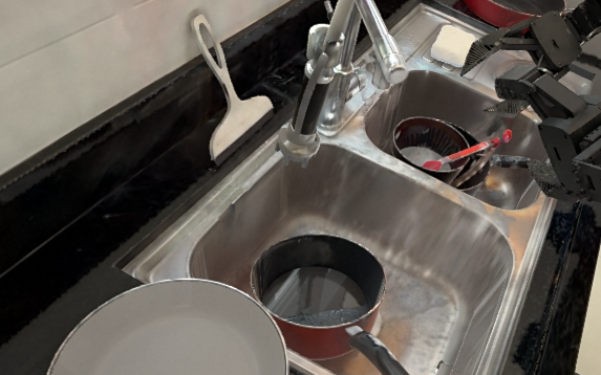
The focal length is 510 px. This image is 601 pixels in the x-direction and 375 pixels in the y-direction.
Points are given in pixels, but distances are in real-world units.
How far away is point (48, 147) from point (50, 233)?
0.327ft

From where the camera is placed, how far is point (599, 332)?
1.60m

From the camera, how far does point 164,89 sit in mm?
669

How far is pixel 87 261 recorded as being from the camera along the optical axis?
61.0cm

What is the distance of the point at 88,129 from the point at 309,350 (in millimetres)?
375

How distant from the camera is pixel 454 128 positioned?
918 mm

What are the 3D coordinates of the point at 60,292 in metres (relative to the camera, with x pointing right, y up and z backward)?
(-0.234, -0.109, -0.582)

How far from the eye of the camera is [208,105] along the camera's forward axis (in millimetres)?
766

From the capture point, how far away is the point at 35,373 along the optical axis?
20.59 inches

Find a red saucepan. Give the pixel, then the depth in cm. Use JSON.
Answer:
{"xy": [314, 270], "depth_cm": 84.2}

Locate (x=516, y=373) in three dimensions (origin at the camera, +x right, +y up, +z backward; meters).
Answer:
(0.250, -0.215, -0.542)

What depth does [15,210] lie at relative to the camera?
1.852ft

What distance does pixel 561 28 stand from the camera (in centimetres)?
68.5

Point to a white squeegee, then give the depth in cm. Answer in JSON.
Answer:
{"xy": [237, 114], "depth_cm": 74.2}
